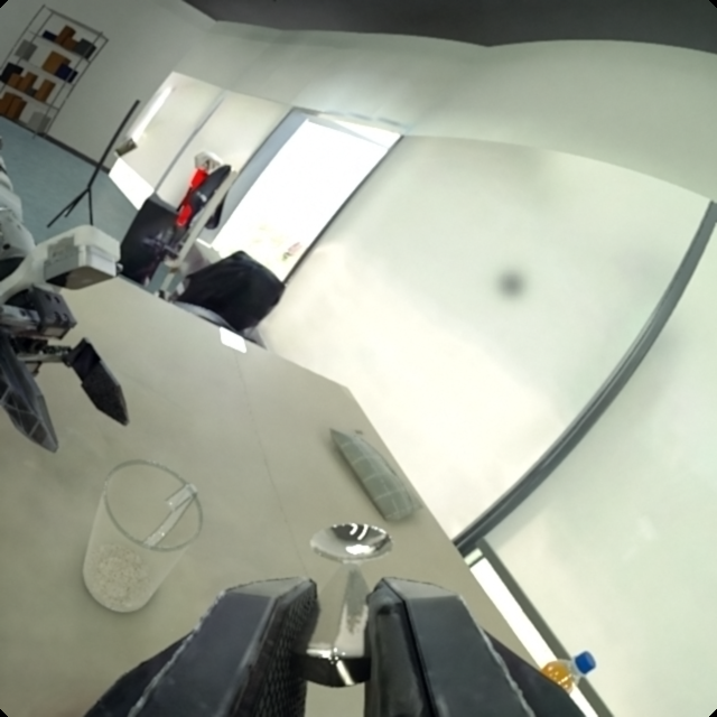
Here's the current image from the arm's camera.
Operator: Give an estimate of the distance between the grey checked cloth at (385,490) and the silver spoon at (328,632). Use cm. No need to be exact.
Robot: Around 58 cm.
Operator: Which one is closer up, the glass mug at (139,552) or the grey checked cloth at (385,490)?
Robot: The glass mug sits closer.
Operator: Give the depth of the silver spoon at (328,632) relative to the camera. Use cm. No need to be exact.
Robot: Somewhere near 3 cm.
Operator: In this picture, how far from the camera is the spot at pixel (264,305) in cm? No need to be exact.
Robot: 174 cm.
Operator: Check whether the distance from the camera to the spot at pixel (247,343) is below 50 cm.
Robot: no
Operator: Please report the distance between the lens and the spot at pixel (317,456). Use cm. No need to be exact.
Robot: That's 59 cm.
